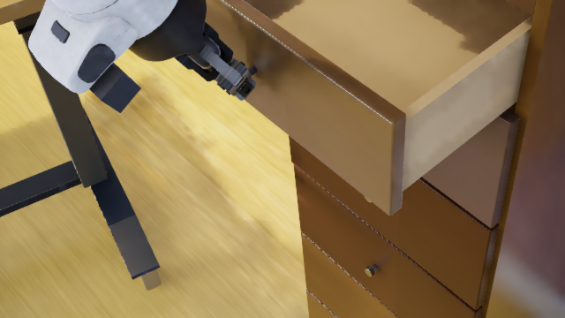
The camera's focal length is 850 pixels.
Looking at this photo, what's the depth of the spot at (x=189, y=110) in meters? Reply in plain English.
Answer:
2.22 meters from the camera.
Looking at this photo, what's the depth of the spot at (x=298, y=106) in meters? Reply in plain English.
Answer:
0.76 meters from the camera.
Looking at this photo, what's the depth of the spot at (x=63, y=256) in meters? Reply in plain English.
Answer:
1.94 meters from the camera.
